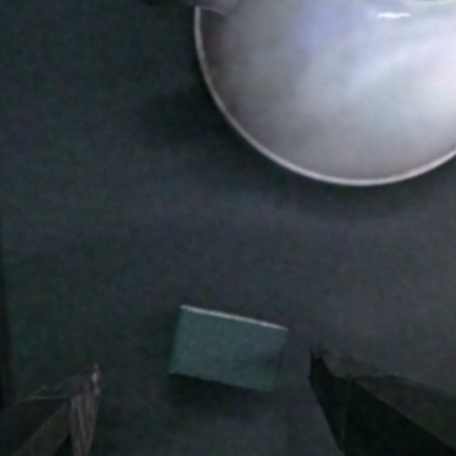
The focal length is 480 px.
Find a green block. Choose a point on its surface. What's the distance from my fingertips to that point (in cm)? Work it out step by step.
Where the fingertips would meet: at (206, 361), depth ≈ 15.0 cm
Green block: at (246, 342), depth ≈ 15.5 cm
Forward = object depth - fingertip depth = 15.5 - 15.0 = 0.5 cm
Right of the fingertips ≈ 1.3 cm
Down from the fingertips ≈ -0.5 cm
Total distance = sqrt(forward^2 + right^2 + down^2) = sqrt(0.5^2 + 1.3^2 + (-0.5)^2) = 1.5 cm
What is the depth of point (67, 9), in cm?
20.0
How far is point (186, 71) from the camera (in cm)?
19.8
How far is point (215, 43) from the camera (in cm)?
16.4
